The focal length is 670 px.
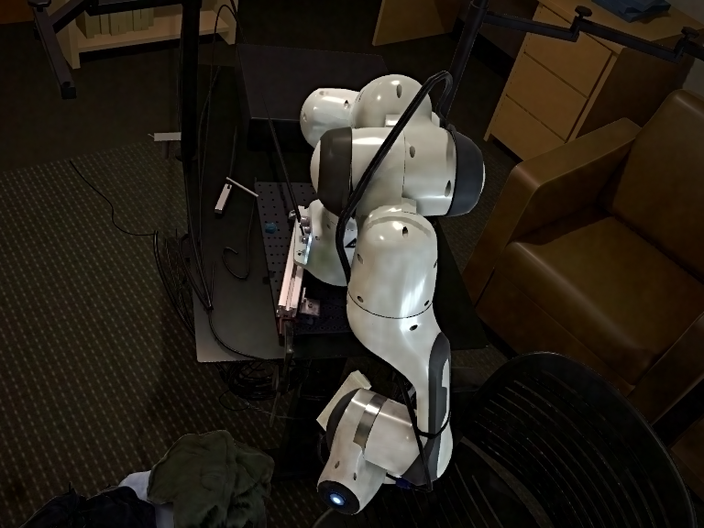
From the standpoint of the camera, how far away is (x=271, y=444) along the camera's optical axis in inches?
77.56

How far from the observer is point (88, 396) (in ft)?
6.429

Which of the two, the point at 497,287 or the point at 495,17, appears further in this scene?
the point at 497,287

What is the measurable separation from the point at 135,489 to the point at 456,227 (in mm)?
1965

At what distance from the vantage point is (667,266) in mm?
2267

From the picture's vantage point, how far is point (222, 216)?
1.516 m

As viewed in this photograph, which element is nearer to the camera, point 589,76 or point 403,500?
point 403,500

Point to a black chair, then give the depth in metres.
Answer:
[618,414], 1.198 metres

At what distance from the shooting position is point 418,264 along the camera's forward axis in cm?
78.3

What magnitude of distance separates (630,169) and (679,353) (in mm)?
770

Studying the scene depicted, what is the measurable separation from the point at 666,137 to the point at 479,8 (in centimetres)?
115.9

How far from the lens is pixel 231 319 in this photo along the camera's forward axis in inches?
52.12

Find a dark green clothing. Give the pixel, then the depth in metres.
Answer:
[234, 499], 1.088 metres

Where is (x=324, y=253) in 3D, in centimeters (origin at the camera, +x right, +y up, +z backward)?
(-5.5, 2.1, -131.1)

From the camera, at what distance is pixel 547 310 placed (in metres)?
2.129

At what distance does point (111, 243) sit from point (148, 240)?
0.125 meters

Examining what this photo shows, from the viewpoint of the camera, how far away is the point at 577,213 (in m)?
2.376

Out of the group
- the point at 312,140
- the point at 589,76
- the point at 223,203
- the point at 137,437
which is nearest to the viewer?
the point at 312,140

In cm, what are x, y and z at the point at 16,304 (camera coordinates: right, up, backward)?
(-106.3, -12.9, -212.8)
